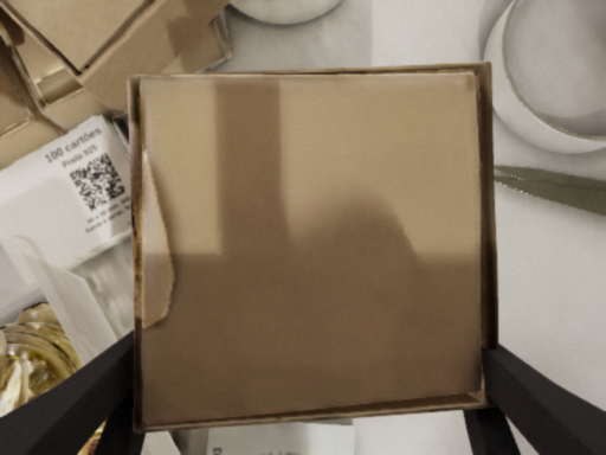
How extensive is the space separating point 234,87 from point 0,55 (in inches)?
5.95

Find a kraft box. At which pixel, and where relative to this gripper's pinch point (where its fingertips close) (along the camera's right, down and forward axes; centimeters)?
[249,190], offset (-1.3, -3.9, -2.1)

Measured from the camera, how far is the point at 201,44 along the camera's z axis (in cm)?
21.8

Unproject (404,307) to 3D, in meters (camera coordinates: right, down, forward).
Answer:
(0.023, 0.018, 0.111)

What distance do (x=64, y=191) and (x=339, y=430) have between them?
0.163 metres

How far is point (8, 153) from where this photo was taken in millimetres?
215

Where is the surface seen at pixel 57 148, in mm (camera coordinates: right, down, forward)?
(-110, -35, 223)

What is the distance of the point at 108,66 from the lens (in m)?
0.175

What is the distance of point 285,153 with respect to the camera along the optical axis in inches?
4.36

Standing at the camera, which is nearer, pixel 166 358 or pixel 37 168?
pixel 166 358

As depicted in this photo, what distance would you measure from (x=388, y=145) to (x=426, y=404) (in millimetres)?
59

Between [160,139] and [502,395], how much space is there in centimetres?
9.1

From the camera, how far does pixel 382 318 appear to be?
0.362 feet

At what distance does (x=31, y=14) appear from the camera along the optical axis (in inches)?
6.80

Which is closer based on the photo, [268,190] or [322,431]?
[268,190]

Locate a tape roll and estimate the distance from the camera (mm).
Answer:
(509, 93), 213 mm

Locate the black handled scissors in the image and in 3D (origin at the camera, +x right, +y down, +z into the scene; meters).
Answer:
[548, 181], at (0.113, -0.021, 0.228)

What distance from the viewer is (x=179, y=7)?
18.1 centimetres

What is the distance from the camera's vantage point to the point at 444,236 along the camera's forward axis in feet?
0.365
